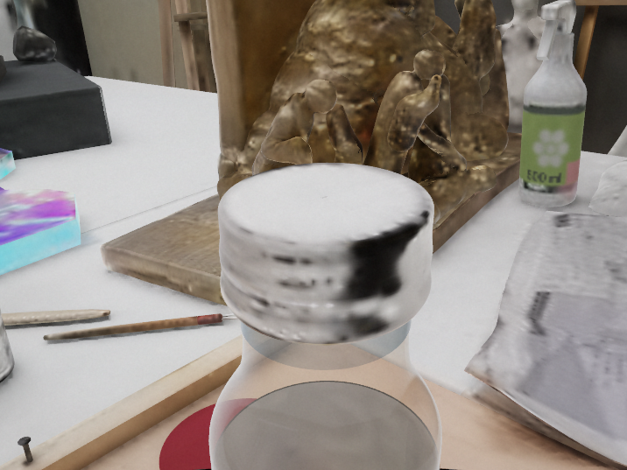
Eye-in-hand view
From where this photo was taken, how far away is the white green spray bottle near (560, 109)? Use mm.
680 millimetres

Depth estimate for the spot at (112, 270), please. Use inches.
25.4 inches

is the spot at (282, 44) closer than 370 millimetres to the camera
no

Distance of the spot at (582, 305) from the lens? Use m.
0.511 metres

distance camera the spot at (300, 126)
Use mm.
552 millimetres

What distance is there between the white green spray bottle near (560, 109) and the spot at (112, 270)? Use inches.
20.0 inches

